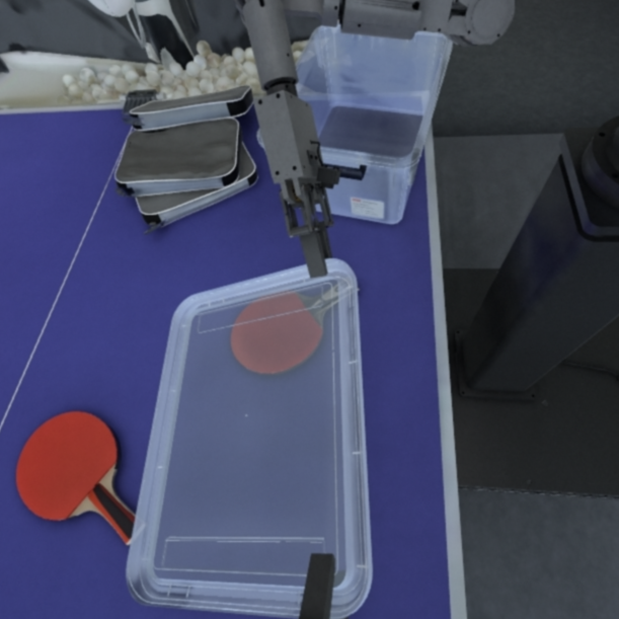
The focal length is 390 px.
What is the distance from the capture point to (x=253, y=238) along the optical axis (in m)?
0.818

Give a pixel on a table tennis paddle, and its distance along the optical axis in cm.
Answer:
[72,476], 62.5 cm

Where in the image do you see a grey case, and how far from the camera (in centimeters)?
[188,151], 88.9 centimeters

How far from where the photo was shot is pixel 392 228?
0.779 metres

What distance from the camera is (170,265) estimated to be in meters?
0.815

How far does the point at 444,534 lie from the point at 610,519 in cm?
96.2

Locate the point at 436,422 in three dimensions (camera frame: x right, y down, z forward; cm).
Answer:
(20.0, 17.7, 59.1)

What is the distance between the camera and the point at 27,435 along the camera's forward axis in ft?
2.251

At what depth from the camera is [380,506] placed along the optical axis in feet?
1.805

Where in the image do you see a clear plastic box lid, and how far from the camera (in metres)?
(292, 469), 0.424 metres

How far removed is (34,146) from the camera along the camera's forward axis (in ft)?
3.501

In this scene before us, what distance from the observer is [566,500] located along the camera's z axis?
3.697 feet

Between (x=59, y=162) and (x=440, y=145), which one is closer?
(x=59, y=162)

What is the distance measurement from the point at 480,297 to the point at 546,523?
72.6cm

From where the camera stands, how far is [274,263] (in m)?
0.780

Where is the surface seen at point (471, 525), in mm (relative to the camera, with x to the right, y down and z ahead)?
(497, 657, 1139)

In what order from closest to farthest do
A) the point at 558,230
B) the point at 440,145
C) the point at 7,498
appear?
the point at 558,230
the point at 7,498
the point at 440,145

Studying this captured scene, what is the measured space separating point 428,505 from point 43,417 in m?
0.654

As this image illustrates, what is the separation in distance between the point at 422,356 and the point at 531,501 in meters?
0.867

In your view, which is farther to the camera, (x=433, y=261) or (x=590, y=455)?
(x=590, y=455)
